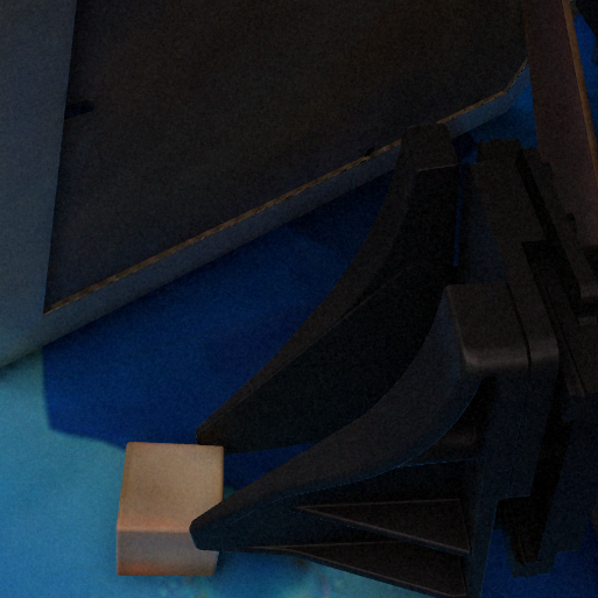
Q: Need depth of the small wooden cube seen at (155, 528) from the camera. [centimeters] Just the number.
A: 22.2
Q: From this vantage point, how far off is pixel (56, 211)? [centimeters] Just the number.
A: 24.0
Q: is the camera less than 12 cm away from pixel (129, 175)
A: no
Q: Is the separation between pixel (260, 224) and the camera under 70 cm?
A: yes
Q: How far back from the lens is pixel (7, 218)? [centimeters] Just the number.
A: 22.2
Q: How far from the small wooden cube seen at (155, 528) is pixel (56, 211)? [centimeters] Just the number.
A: 9.9
